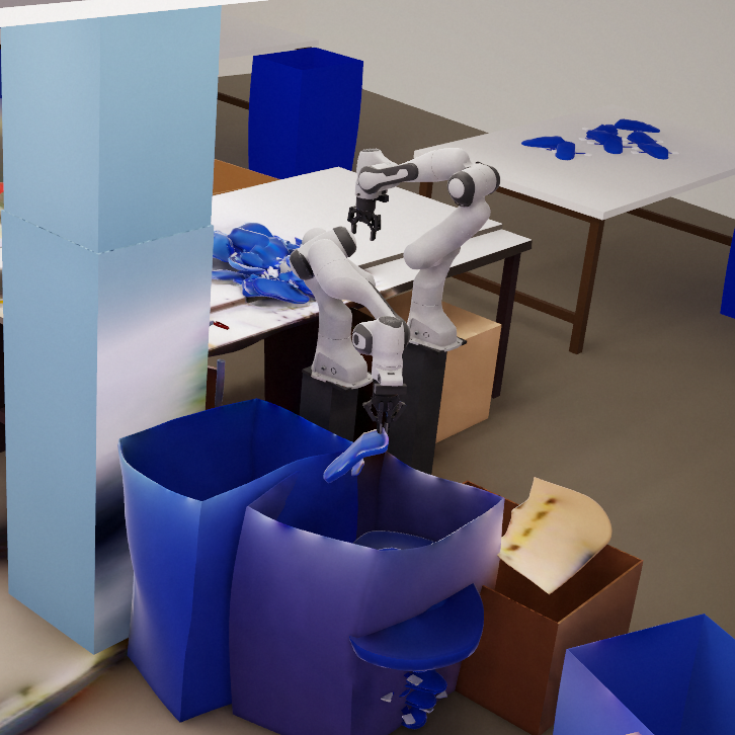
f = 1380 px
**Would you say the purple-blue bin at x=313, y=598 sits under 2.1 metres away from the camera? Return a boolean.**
False

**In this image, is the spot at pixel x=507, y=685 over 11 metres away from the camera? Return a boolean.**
False

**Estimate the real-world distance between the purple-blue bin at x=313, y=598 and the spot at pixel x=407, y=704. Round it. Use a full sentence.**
The estimated distance from the spot at pixel x=407, y=704 to the purple-blue bin at x=313, y=598 is 0.6 metres.

